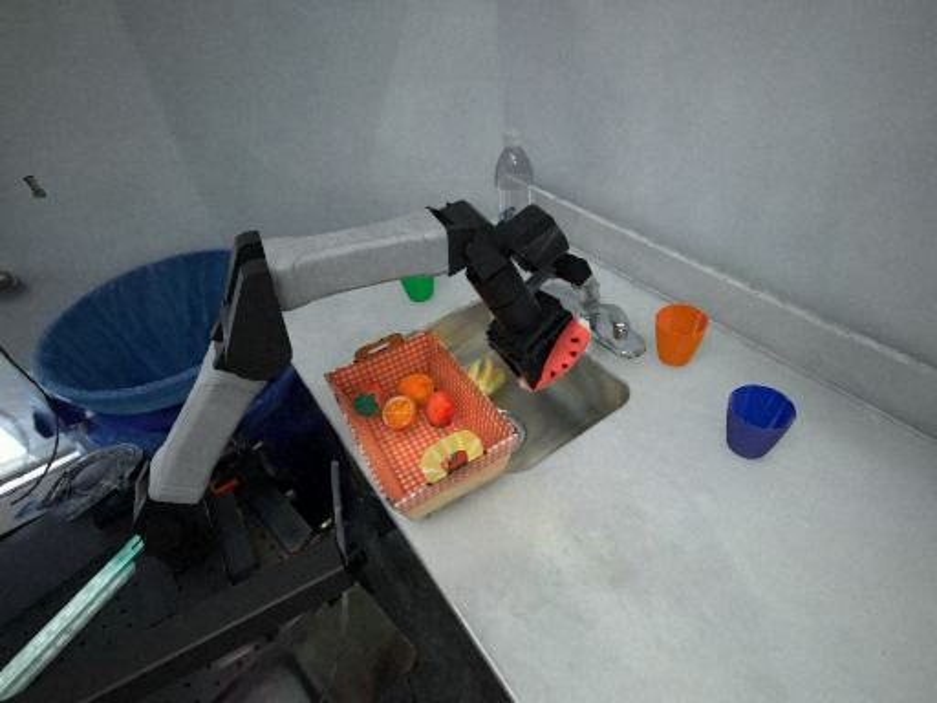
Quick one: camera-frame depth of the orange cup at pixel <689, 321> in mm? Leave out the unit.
835
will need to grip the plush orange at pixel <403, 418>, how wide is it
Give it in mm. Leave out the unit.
54
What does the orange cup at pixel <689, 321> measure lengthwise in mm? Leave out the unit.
99
